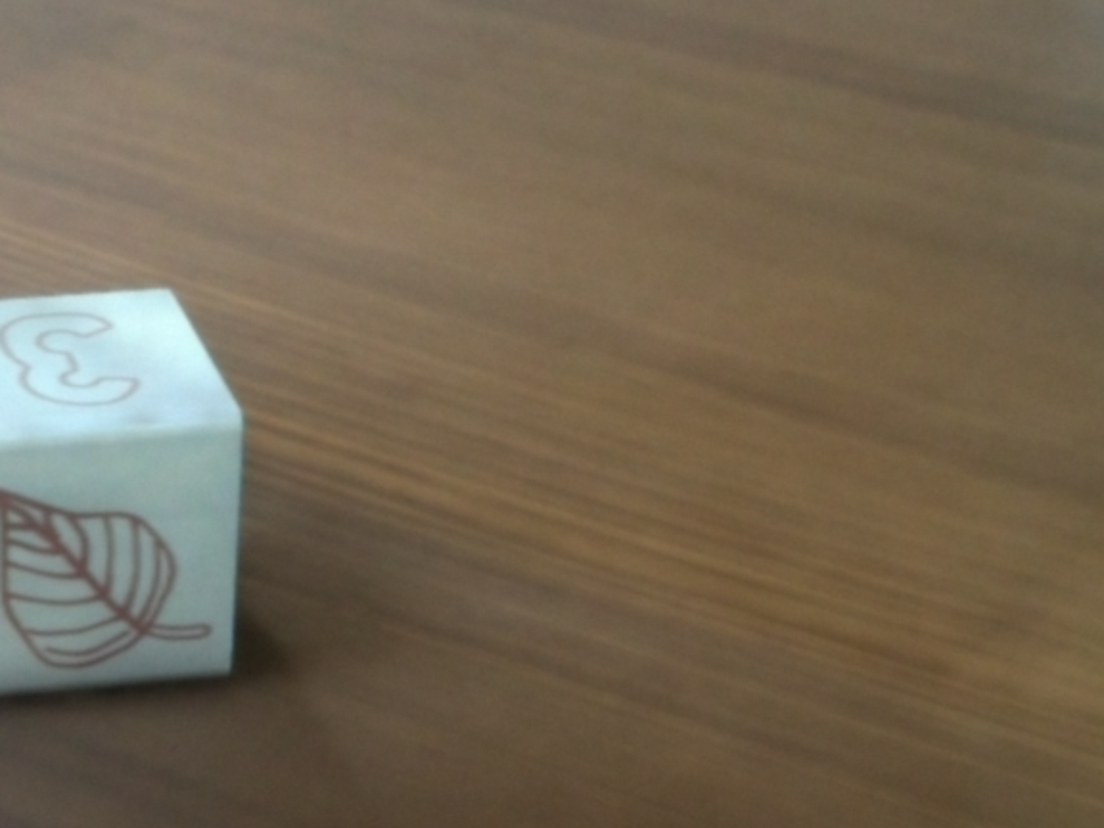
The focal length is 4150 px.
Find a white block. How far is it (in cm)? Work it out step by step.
Position in the image: (66, 516)
Edge pixels: (46, 297), (74, 689)
Size in the image = sqrt((74 - 46)^2 + (689 - 297)^2) = 393 px
True size ≈ 4.0 cm
Depth = focal length * true size / size in the image = 4150 * 4.0 / 393 = 42.2 cm
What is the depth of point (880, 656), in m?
0.41
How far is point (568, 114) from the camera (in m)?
0.54
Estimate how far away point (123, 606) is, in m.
0.40
